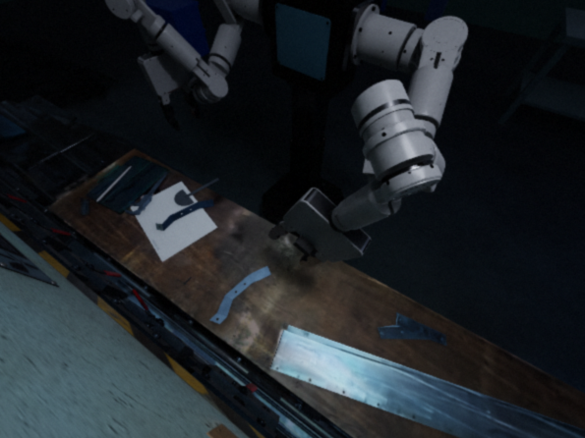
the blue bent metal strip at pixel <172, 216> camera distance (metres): 0.910
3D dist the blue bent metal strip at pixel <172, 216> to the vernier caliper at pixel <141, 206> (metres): 0.139
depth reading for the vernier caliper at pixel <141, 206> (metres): 0.931
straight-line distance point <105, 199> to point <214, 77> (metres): 0.645
